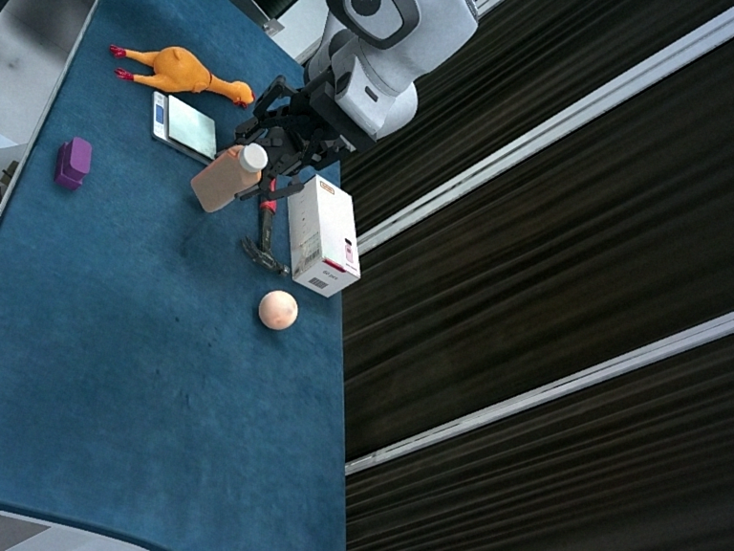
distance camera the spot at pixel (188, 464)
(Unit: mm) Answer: roughly 853 millimetres
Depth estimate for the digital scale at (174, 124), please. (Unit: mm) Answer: roughly 1120 millimetres
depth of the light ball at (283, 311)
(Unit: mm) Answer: roughly 1056 millimetres
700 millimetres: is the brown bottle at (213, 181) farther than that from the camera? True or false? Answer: true
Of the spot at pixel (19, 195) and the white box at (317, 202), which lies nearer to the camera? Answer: the spot at pixel (19, 195)
